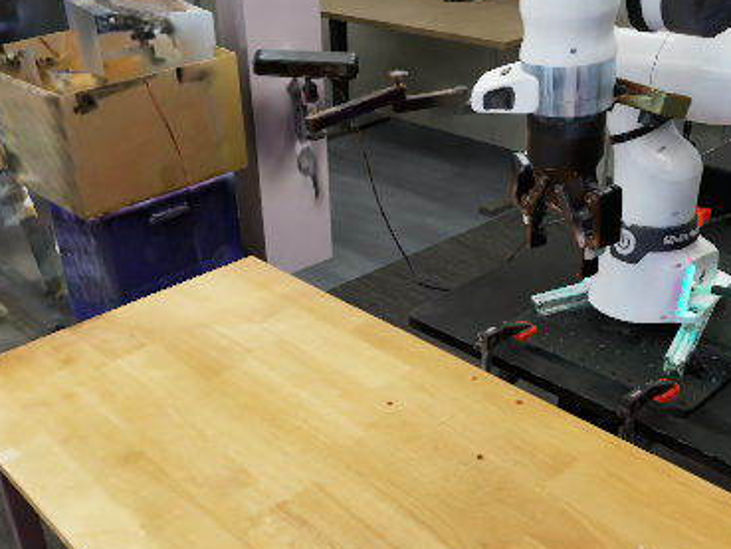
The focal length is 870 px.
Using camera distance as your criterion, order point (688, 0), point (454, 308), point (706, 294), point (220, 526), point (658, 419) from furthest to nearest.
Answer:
point (454, 308) → point (706, 294) → point (658, 419) → point (220, 526) → point (688, 0)

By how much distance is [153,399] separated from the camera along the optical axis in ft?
3.909

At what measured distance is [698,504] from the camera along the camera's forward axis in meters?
0.983

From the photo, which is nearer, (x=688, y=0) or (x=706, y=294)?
(x=688, y=0)

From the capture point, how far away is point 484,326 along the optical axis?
1.345 metres

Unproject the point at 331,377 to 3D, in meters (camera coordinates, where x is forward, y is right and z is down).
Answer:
(1.231, -0.049, 0.148)

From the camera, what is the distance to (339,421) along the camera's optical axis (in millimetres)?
1137

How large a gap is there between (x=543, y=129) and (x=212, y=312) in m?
0.731

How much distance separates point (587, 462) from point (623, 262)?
0.320 metres

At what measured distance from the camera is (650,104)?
0.853 meters

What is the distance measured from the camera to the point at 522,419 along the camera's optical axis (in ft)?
3.717

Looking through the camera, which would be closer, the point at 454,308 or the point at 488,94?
the point at 488,94

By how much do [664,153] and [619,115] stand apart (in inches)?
3.03

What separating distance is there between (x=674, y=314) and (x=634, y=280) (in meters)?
0.075

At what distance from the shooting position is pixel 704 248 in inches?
50.00

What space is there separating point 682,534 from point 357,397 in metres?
0.443

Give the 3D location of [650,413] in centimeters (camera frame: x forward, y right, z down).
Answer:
(113.5, 36.7, 18.0)

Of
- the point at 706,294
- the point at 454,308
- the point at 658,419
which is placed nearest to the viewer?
the point at 658,419

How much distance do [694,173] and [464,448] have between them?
47.3cm

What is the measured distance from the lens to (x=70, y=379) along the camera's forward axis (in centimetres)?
124.2

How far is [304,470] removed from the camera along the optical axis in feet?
3.435

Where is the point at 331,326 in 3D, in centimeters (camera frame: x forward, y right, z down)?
(136.3, -5.4, 8.2)

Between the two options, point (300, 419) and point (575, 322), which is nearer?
point (300, 419)
